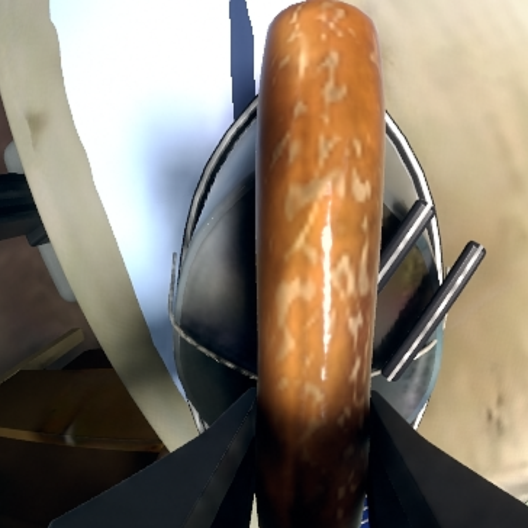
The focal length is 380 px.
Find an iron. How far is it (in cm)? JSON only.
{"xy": [296, 293], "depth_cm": 8.3}
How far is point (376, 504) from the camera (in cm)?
8.7
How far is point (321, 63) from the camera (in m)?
0.076
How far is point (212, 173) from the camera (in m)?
0.166
